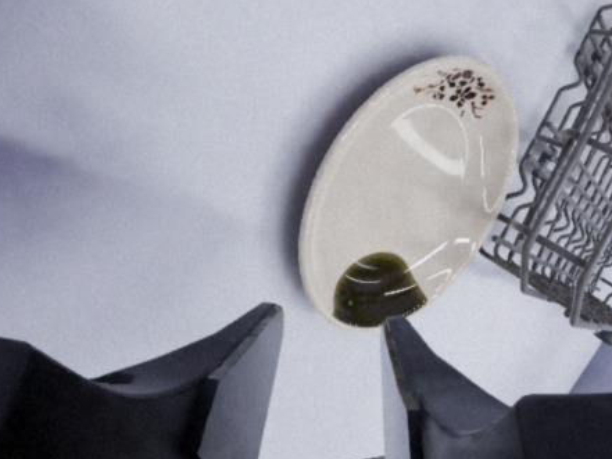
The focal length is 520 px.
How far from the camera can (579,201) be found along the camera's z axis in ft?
1.36

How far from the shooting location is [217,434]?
0.288 feet

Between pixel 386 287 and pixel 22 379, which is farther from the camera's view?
pixel 386 287

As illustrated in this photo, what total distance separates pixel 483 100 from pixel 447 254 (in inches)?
3.87

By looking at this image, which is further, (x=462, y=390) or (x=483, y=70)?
(x=483, y=70)

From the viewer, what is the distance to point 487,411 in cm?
7.2

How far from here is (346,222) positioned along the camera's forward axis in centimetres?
24.8

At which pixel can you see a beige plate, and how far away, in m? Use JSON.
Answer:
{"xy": [360, 239], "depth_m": 0.260}

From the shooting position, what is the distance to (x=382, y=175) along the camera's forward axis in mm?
248

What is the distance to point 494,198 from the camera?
300 millimetres

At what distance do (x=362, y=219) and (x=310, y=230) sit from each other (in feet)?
0.16

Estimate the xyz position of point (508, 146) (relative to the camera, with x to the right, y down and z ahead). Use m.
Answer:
(0.115, -0.049, 0.280)

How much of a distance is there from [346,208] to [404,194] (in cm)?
3.9

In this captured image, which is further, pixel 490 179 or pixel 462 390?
pixel 490 179

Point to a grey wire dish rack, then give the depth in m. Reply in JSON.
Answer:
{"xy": [575, 304], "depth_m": 0.231}

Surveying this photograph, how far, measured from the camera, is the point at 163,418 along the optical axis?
6.8cm

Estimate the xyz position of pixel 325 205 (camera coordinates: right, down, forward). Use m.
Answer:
(0.009, -0.010, 0.231)

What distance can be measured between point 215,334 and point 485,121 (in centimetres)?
21.3

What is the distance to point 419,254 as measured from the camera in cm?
29.9
